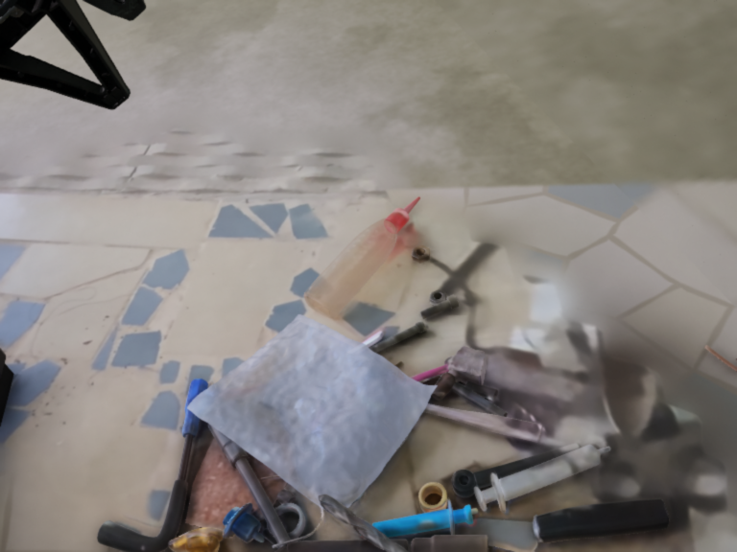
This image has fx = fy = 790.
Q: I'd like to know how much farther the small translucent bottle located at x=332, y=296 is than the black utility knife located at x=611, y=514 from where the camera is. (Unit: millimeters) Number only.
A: 173
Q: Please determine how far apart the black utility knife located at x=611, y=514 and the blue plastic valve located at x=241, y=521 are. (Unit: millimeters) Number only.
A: 254
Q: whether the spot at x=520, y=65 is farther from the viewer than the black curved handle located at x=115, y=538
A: yes
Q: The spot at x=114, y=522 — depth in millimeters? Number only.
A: 590
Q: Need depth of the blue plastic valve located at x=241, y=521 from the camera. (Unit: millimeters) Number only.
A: 558
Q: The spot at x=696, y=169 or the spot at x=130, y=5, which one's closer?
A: spot at x=130, y=5
